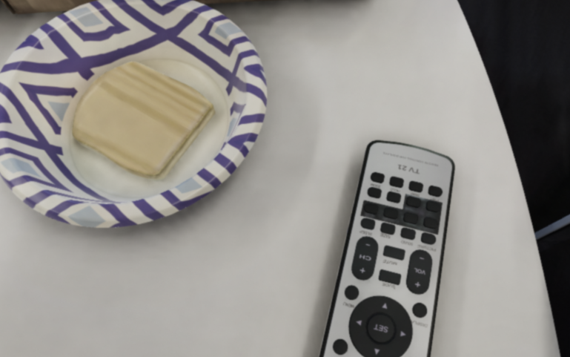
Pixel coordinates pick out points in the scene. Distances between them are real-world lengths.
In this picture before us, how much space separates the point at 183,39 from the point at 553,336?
27.1 centimetres

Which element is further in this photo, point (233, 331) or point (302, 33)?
point (302, 33)

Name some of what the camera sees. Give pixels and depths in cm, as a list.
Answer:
- remote control (408,193): 21.4 cm
- wooden slab (141,128): 25.2 cm
- patterned paper plate (215,46): 25.9 cm

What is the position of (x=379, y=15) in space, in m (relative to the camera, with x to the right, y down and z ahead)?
(0.067, -0.115, 0.294)

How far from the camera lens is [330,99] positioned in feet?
0.878

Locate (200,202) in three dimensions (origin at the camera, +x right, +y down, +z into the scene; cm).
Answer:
(-4.9, 1.4, 24.2)

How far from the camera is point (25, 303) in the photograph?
224 millimetres

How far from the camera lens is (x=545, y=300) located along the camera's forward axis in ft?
0.686

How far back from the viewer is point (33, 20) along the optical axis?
30.7cm

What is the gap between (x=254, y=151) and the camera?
0.836ft

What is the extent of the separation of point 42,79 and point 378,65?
0.206 metres

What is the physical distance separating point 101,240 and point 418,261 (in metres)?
0.173

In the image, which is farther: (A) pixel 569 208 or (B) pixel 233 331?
(A) pixel 569 208

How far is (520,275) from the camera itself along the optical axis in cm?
21.5

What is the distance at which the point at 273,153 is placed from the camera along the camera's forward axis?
253 mm

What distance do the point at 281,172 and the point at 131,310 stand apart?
0.365ft

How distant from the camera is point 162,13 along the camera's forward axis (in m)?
0.261

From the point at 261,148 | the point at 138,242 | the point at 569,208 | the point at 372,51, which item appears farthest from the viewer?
the point at 569,208
